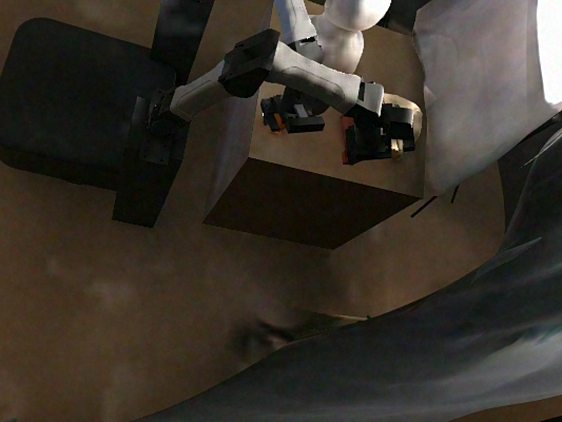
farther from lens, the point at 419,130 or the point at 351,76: the point at 419,130
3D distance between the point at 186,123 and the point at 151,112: 0.11 m
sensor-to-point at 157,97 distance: 1.41 m
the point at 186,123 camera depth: 1.29 m
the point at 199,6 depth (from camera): 1.61 m
